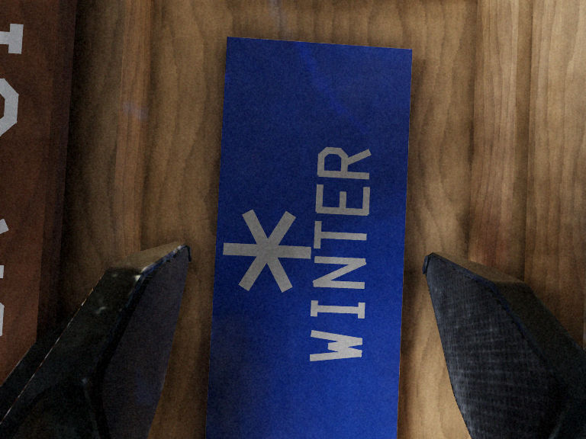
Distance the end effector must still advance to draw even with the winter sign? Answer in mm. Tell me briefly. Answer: 8 mm forward.
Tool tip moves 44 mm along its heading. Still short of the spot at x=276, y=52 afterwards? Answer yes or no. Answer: no
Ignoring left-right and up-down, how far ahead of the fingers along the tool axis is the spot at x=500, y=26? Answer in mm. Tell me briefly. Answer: Approx. 24 mm.
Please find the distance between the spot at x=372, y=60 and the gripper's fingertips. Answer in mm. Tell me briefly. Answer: Close to 53 mm.
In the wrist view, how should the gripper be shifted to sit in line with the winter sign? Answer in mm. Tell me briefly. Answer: 6 mm right and 10 mm up in the tool frame.
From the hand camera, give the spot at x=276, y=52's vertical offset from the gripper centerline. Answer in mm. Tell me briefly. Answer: Should be 45 mm up.
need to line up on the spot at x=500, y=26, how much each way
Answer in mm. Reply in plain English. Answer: Needs 48 mm right and 51 mm up to point at the spot at x=500, y=26.
